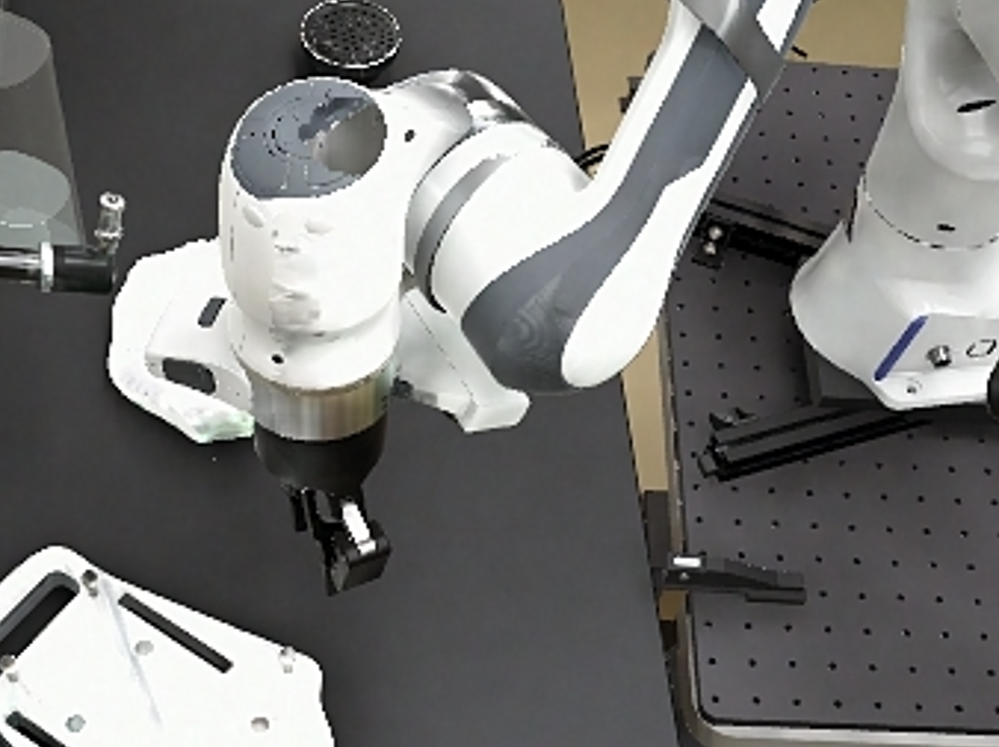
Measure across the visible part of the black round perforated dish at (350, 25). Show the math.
True size ≈ 8.9 cm
Edges: (301, 29), (398, 50)
Size in the image = √((398 - 301)² + (50 - 29)²) = 99 px
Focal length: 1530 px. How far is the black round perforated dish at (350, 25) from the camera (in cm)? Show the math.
Distance = focal length · true size / size in the image = 1530 · 8.9 / 99 = 137.5 cm
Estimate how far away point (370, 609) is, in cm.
111.0
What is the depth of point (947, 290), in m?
1.128
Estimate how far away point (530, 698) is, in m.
1.086
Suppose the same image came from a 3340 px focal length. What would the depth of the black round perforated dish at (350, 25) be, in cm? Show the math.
Distance = focal length · true size / size in the image = 3340 · 8.9 / 99 = 300.3 cm
